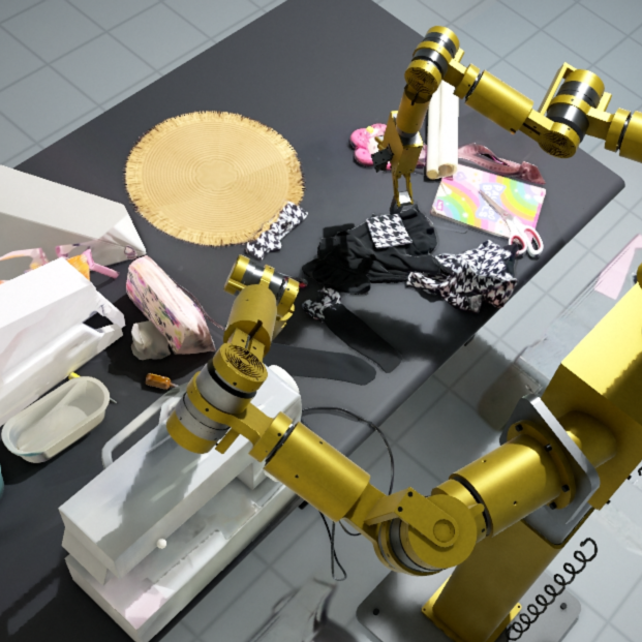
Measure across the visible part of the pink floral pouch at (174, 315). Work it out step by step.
Physical size ~ 21.4 cm
Opposite edges: (131, 262), (203, 352)
Size in the image = sqrt((203 - 131)**2 + (352 - 262)**2) = 115 px
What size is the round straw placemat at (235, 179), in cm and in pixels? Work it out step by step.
Physical size ~ 39.0 cm
Opposite edges: (121, 179), (302, 179)
Size in the image = 302 - 121 = 181 px
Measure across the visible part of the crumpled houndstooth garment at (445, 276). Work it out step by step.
Physical size ~ 23.1 cm
Opposite edges: (408, 276), (513, 276)
Size in the image = 513 - 408 = 105 px
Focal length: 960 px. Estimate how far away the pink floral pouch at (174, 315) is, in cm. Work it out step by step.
Depth = focal length * physical size / size in the image = 960 * 21.4 / 115 = 178.6 cm
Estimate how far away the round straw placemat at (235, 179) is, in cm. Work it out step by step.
Depth = focal length * physical size / size in the image = 960 * 39.0 / 181 = 206.9 cm
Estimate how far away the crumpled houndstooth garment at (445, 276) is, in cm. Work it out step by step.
Depth = focal length * physical size / size in the image = 960 * 23.1 / 105 = 211.2 cm
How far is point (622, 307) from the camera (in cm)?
141.1
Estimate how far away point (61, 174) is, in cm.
205.3
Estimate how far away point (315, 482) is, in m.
1.291
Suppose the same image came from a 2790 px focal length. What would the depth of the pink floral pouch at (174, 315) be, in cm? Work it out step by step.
Depth = focal length * physical size / size in the image = 2790 * 21.4 / 115 = 519.2 cm
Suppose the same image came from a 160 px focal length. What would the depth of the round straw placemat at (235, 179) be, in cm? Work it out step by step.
Depth = focal length * physical size / size in the image = 160 * 39.0 / 181 = 34.5 cm
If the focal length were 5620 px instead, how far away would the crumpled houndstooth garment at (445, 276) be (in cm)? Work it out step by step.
Depth = focal length * physical size / size in the image = 5620 * 23.1 / 105 = 1236.4 cm
